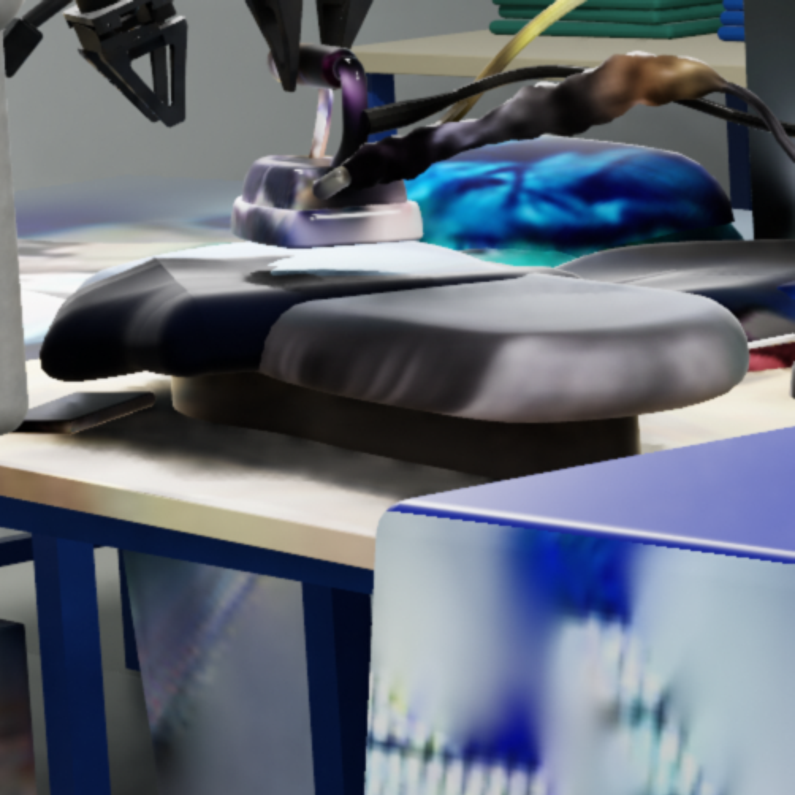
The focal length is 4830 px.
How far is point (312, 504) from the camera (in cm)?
311.1
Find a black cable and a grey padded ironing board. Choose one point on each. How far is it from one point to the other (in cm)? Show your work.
Black cable: at (409, 114), depth ~ 329.7 cm
Grey padded ironing board: at (407, 393), depth ~ 310.3 cm
Gap across the image ~ 19.3 cm
Depth gap = 329.7 - 310.3 = 19.4 cm
Distance = sqrt(gap across the image**2 + depth gap**2) = sqrt(19.3**2 + 19.4**2) = 27.4 cm
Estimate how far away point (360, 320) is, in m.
3.172
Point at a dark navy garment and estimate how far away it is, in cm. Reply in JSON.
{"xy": [171, 333], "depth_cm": 327.4}
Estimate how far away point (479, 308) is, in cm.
316.0
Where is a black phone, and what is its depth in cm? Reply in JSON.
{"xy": [119, 404], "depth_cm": 352.9}
